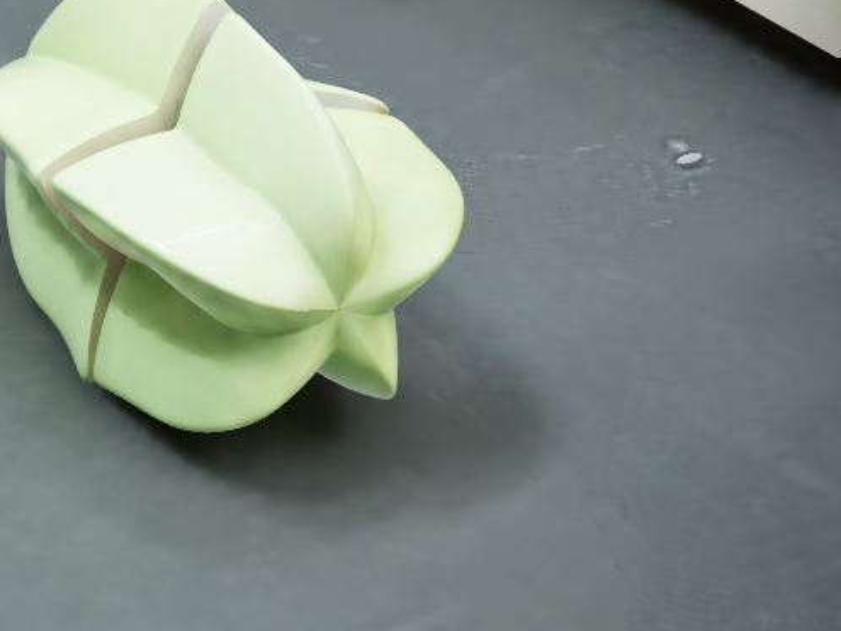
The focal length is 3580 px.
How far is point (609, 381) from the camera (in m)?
0.46
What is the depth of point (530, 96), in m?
0.52
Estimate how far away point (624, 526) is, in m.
0.43
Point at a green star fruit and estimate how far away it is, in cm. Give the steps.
Pixel: (240, 317)
Endpoints: (142, 410), (340, 109)
Span in pixels = sqrt((340 - 142)^2 + (410 - 109)^2) = 360 px
Physical span: about 4.5 cm
Depth = focal length * physical span / span in pixels = 3580 * 4.5 / 360 = 44.8 cm
